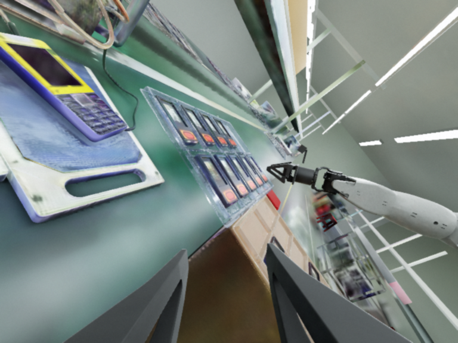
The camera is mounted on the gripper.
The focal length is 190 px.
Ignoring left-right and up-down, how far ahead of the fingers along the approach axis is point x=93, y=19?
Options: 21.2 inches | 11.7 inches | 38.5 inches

11.7 inches

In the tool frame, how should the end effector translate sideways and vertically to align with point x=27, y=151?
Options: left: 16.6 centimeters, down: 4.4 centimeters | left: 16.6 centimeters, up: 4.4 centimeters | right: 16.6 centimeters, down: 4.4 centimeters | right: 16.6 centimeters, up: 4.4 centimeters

left: 16.6 centimeters, up: 4.4 centimeters

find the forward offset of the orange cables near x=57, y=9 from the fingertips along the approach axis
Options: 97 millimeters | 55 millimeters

97 millimeters

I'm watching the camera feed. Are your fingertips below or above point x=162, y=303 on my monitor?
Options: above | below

above

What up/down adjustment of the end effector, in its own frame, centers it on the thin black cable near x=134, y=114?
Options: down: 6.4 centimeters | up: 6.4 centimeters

up: 6.4 centimeters

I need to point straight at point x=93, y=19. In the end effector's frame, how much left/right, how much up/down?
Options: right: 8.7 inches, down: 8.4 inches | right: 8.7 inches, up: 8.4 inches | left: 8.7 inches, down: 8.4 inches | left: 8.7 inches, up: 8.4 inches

left: 8.7 inches, up: 8.4 inches

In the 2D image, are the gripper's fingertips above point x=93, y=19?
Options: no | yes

no

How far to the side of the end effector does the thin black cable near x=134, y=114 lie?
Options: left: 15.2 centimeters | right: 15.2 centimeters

left: 15.2 centimeters

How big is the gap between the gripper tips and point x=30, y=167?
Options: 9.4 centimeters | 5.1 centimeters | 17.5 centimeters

17.5 centimeters

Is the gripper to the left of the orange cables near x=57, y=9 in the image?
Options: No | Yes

No

